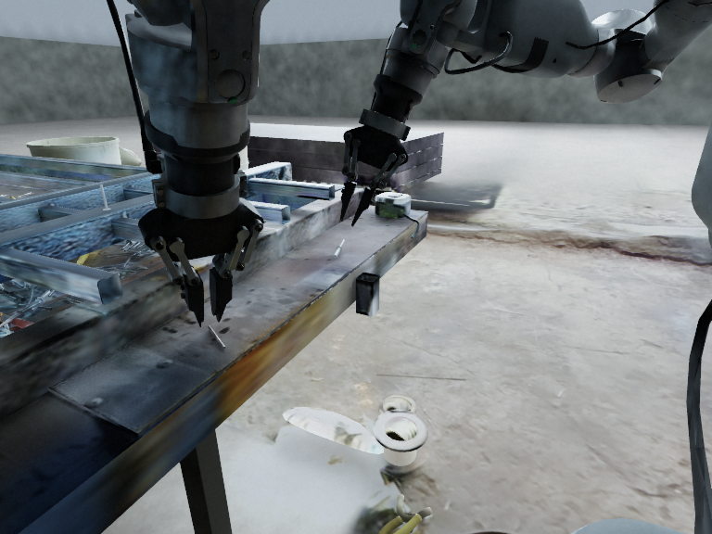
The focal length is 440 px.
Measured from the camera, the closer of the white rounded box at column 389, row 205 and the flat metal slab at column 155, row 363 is the flat metal slab.
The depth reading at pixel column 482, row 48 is 22 inches.
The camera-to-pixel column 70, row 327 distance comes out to 14 inches.
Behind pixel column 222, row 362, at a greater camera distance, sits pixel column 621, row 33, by 7 inches.
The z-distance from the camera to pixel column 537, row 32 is 22 inches.
